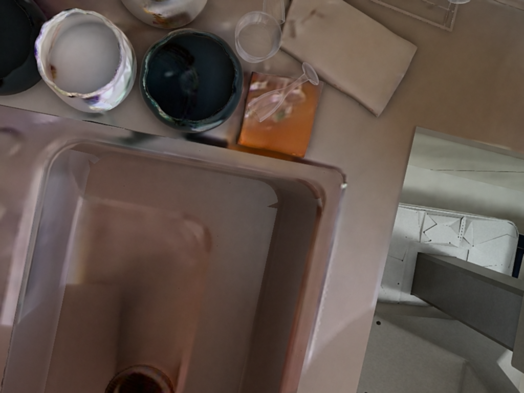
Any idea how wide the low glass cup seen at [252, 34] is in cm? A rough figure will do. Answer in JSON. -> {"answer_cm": 5}
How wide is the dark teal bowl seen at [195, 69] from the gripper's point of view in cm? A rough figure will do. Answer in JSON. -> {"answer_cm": 11}
